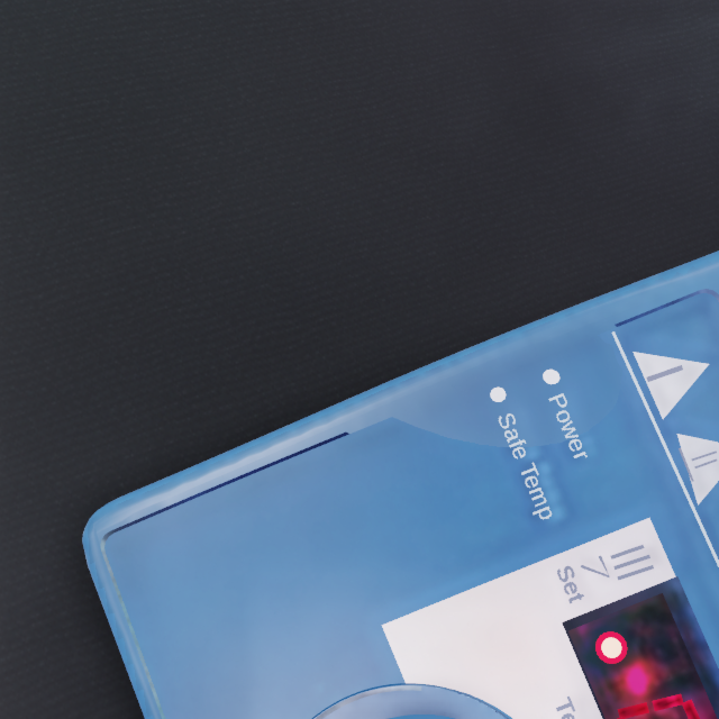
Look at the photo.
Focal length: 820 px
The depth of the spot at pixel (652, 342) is 113 mm.
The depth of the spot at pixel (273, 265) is 161 mm.
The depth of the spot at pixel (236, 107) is 166 mm.
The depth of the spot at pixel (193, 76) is 166 mm.
